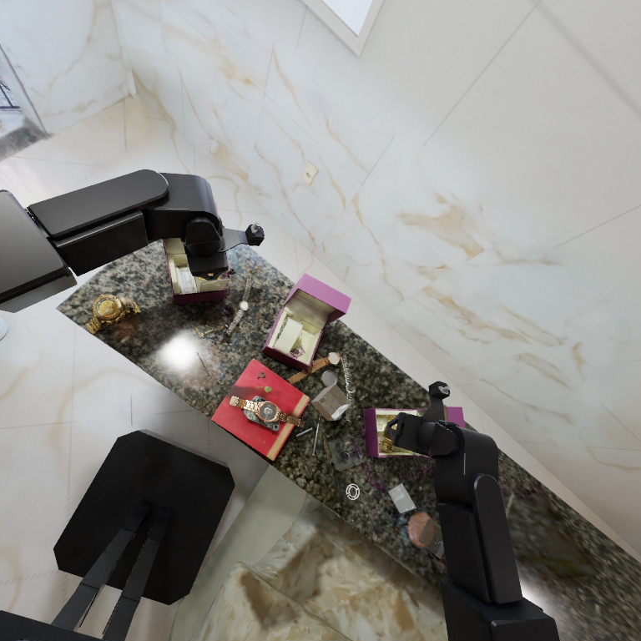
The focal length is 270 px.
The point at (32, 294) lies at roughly 25.1 centimeters from the camera.
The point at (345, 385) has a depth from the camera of 68.5 centimeters.
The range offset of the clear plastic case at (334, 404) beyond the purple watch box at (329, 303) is 9.0 centimeters.
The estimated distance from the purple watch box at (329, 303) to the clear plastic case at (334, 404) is 25.5 centimeters.
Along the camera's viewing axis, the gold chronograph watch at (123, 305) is 48.0 centimeters out.
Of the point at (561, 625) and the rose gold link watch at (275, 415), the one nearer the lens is the rose gold link watch at (275, 415).
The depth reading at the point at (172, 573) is 95.7 centimeters.
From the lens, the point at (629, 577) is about 83.9 centimeters away.
